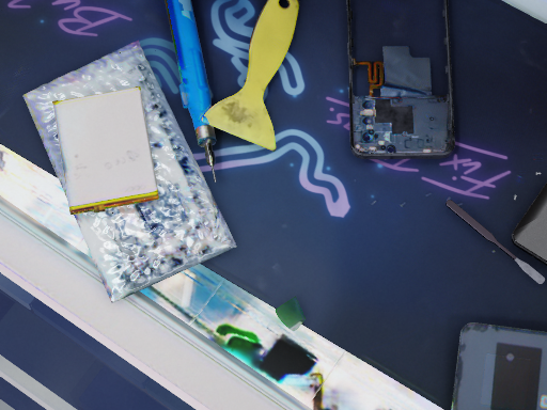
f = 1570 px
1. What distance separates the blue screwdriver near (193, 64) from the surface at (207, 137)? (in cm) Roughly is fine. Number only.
6
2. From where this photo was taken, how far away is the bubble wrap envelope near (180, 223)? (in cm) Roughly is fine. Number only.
112
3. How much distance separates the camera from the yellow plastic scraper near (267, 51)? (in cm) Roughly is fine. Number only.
116
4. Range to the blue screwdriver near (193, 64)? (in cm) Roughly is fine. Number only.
115
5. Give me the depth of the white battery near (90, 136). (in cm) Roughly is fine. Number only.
114
